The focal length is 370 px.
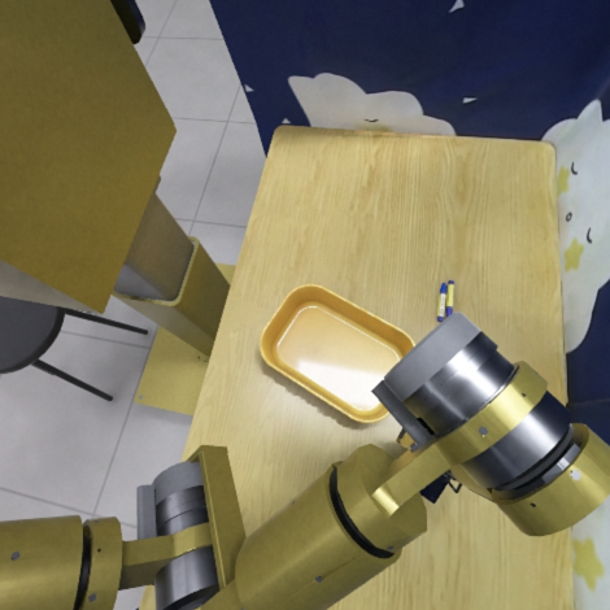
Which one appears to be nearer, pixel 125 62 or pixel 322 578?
pixel 322 578

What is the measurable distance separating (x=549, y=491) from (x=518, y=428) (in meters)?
0.028

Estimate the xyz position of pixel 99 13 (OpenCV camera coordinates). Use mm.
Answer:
(-212, -300, 370)

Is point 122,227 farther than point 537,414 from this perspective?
Yes

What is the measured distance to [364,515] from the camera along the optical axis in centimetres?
21.9

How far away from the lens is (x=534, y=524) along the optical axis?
0.183 meters

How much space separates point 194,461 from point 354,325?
381mm

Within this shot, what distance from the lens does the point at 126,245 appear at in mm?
474

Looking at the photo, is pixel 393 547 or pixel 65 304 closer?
pixel 393 547

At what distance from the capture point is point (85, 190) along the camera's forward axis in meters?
0.391

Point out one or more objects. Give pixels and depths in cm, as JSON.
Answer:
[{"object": "yellow plastic tray", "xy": [303, 340], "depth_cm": 68.0}]

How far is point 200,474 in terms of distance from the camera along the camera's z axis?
37.7cm

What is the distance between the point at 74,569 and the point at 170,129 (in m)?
0.516

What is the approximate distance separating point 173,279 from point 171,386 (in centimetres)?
61.0

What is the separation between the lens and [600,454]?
0.179 meters

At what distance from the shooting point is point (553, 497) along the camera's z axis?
0.175m

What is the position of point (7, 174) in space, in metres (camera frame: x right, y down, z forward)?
(-0.251, -0.110, 0.305)

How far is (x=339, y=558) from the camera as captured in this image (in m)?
0.223
